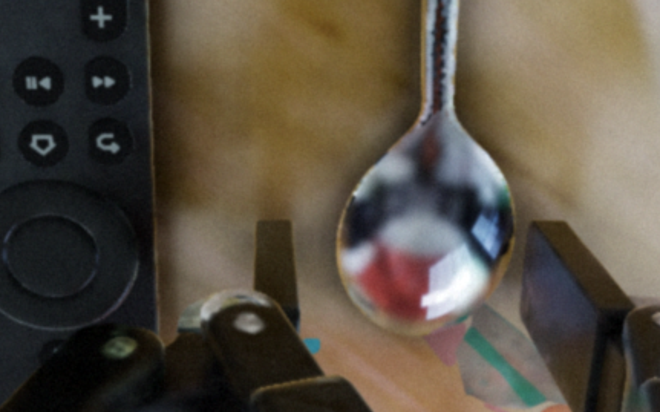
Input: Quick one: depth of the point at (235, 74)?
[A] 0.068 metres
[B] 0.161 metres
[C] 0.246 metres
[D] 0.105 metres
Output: B
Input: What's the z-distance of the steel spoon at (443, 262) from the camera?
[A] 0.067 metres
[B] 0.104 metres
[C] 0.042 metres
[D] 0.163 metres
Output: D
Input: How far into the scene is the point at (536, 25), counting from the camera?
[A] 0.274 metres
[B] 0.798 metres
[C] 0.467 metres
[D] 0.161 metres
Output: D
